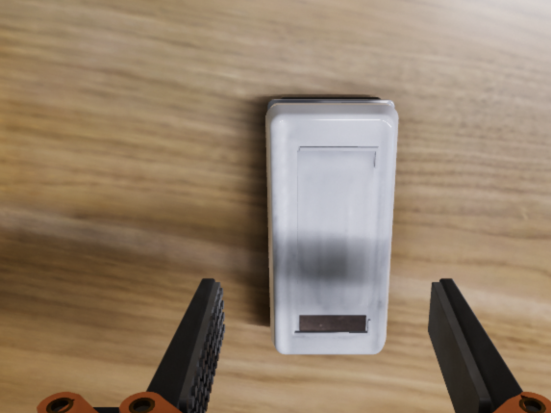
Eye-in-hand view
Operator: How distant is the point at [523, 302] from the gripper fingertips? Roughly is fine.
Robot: 0.12 m
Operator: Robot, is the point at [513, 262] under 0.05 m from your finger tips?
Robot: nope
